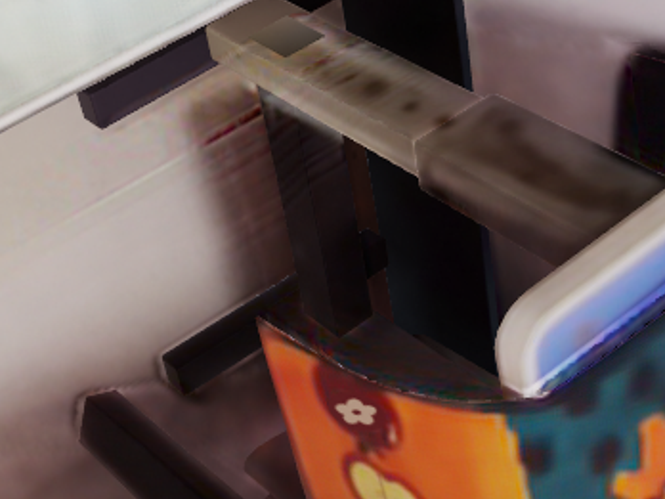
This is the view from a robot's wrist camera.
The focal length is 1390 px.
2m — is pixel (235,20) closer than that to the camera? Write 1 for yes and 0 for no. 1
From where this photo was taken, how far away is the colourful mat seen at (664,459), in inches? 30.8in
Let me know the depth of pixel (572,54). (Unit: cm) 92.6cm
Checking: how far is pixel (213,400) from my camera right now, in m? 1.191m
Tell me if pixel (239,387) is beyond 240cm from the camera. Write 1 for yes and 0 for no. 0
